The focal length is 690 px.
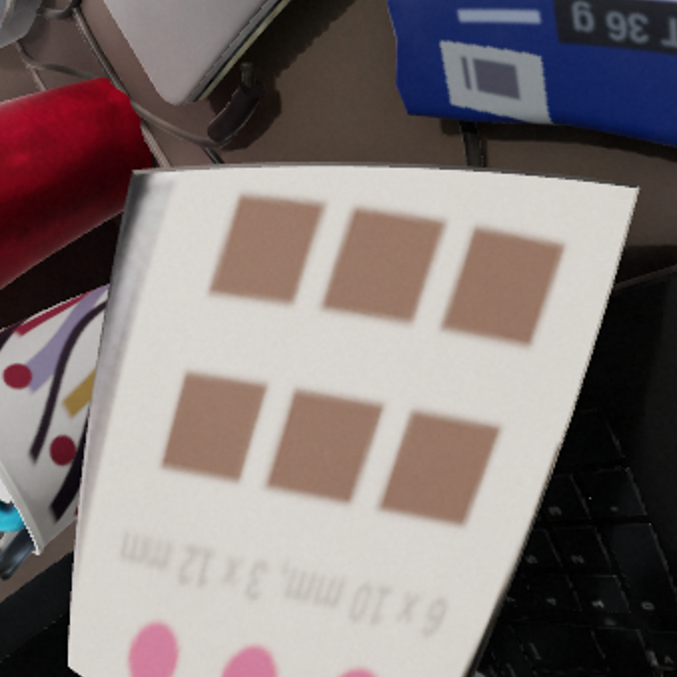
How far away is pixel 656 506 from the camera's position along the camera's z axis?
0.520ft

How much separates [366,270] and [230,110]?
0.137 meters

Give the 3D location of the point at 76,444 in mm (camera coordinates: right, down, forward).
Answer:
(-90, 33, 223)

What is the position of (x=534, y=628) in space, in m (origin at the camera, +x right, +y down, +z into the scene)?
(0.068, 0.097, 0.213)

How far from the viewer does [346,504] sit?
96 millimetres

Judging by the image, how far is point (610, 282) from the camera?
95 mm

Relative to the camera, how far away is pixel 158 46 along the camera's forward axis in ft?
0.666

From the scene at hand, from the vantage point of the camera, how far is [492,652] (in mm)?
239

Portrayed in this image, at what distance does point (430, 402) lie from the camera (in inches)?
3.77

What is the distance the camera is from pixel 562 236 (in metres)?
0.095

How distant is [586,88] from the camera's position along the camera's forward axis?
127mm

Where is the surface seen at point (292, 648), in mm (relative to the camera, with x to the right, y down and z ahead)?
(-7, 47, 98)

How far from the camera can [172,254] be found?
0.305 ft

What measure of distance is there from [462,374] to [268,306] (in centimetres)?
2.8
